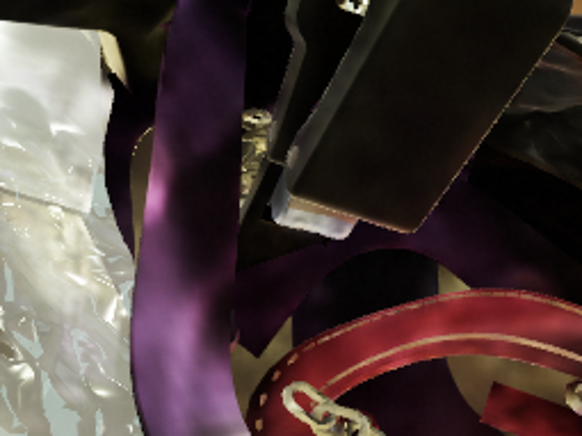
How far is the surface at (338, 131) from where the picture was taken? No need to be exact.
16 centimeters
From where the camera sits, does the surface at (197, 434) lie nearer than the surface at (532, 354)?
yes
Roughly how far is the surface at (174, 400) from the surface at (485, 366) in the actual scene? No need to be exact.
11 centimeters
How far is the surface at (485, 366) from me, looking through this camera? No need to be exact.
25 centimeters
